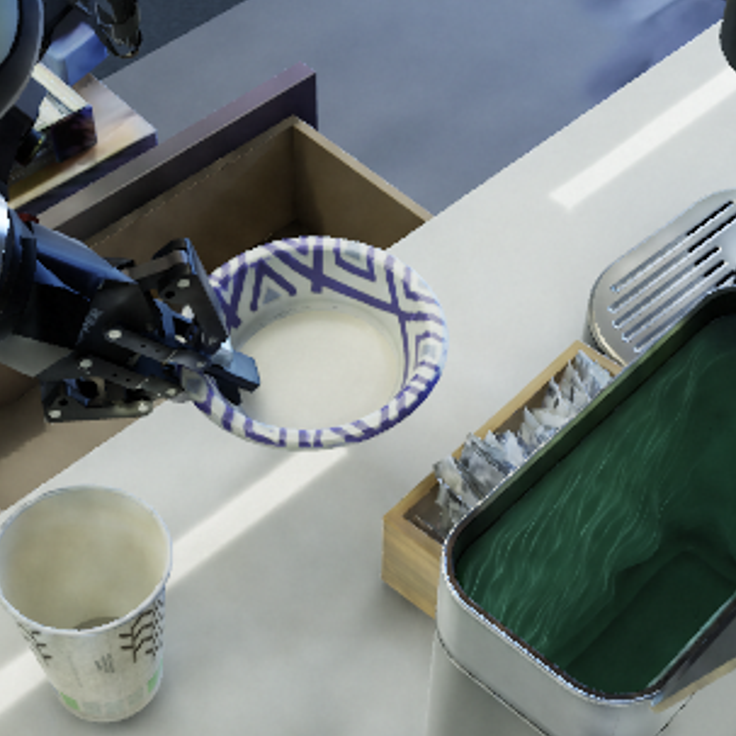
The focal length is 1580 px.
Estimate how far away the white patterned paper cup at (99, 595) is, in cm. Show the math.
Physical span ≈ 8.4 cm
Edge pixels: (26, 641), (172, 551)
Span in pixels = √((172 - 26)² + (641 - 551)²) = 172 px
Depth = focal length · physical span / span in pixels = 1580 · 8.4 / 172 = 77.2 cm
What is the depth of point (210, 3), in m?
2.60
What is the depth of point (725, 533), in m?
0.89
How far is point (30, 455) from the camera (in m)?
1.17
